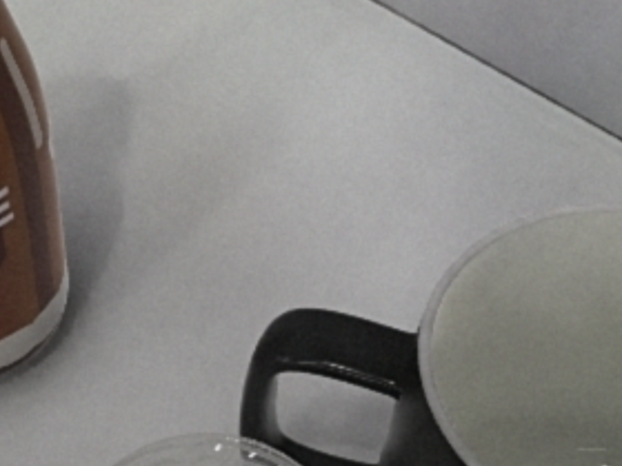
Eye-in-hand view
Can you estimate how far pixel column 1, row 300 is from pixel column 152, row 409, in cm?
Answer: 4.9 cm
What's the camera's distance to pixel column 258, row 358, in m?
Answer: 0.280 m
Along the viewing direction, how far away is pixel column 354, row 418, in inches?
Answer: 14.1 in
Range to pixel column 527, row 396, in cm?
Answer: 33.5 cm
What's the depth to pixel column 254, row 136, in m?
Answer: 0.431 m
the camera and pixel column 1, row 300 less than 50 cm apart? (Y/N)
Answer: Y
